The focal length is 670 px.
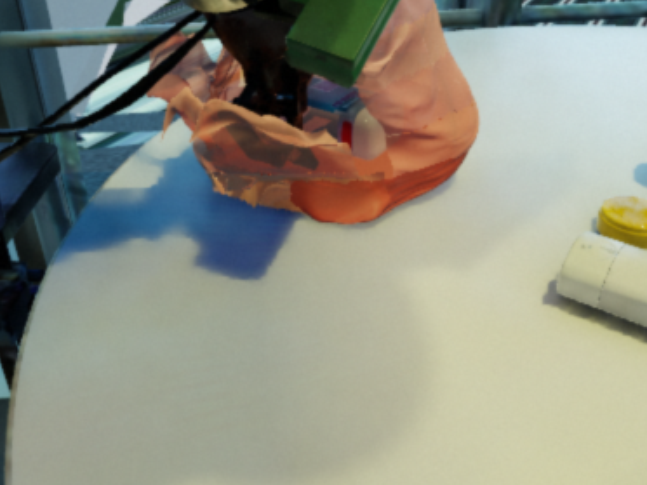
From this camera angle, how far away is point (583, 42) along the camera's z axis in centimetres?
75.1

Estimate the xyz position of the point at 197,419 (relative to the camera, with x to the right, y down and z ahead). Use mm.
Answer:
(-59, 81, 317)

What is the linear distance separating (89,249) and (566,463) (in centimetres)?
29.5

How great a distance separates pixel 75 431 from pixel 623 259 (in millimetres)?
289

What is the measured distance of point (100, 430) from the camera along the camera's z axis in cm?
31.1

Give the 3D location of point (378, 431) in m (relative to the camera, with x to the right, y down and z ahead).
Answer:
(0.024, 0.084, 0.313)

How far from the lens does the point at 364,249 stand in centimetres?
42.7

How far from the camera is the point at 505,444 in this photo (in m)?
0.31

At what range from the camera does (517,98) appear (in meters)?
0.62

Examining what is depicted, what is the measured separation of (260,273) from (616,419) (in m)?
0.20

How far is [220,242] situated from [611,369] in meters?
0.23

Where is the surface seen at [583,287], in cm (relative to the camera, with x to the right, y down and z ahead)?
(13.8, 2.3, 37.0)

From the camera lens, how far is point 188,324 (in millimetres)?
369

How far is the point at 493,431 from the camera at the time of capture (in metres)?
0.32

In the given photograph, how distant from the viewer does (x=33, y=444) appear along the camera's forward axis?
0.30 m

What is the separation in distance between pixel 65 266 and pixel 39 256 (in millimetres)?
1179

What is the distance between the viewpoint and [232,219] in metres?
0.45

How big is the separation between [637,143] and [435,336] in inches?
11.60
